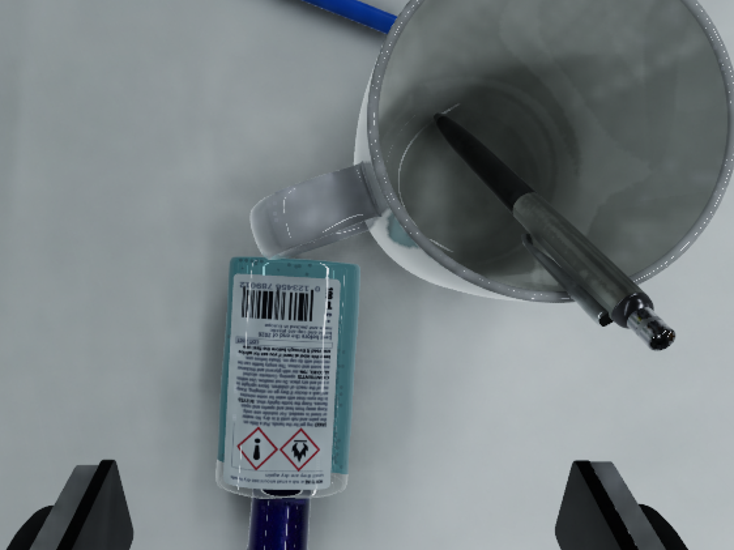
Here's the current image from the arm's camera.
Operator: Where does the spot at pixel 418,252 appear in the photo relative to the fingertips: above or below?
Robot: above
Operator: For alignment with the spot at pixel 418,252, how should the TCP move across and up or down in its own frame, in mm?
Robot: right 19mm, then up 29mm
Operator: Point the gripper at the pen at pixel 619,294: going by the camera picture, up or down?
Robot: up
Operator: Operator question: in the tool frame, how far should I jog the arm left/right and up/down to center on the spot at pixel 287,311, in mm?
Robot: left 18mm, then down 12mm
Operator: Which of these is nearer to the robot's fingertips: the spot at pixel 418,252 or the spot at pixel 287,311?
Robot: the spot at pixel 418,252
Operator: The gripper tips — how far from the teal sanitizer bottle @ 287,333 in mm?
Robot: 78mm
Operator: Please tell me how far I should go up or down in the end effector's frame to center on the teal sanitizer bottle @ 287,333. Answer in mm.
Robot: down 19mm
